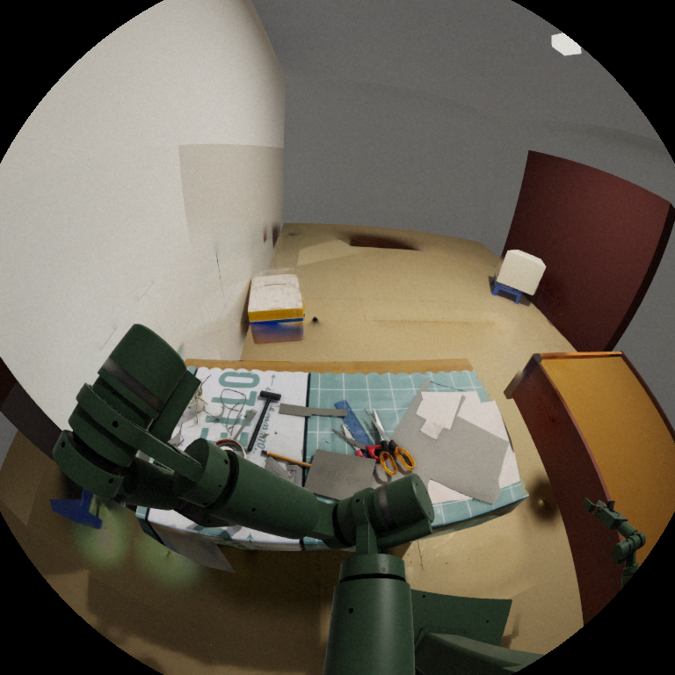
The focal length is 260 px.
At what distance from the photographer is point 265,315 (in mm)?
1802

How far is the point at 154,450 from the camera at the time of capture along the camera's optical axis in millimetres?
134

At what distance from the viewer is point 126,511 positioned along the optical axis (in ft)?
2.80

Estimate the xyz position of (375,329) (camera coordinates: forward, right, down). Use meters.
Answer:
(2.176, 0.320, -0.070)

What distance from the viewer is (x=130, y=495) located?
12.6cm

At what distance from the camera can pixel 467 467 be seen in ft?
1.57

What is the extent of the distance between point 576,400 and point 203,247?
91.30 inches

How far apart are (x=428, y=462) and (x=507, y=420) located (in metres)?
1.44

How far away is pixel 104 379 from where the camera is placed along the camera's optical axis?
0.383 feet

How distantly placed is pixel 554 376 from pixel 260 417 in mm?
1774

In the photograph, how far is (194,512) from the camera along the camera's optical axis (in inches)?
7.72

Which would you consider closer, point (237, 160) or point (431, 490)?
point (431, 490)

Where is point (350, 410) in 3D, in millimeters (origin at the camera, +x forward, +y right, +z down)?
(596, 30, 170)

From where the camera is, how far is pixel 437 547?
91.1 cm

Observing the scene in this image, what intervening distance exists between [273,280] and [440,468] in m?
1.94

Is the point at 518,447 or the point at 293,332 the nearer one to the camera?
the point at 518,447

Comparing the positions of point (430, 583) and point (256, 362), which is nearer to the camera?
point (256, 362)
